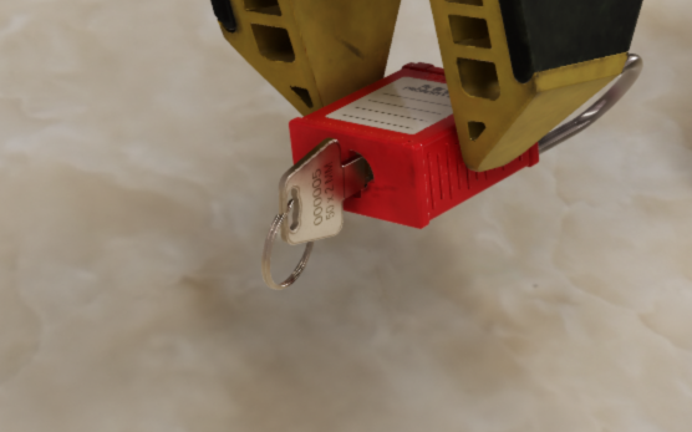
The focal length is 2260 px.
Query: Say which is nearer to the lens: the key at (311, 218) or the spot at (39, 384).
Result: the key at (311, 218)
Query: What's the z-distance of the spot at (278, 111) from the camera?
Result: 0.703 m
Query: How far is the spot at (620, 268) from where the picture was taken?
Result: 0.647 m
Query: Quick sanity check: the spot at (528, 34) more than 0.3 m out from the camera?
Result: yep
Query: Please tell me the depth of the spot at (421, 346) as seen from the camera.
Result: 0.618 m
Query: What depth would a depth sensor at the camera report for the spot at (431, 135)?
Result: 0.506 m
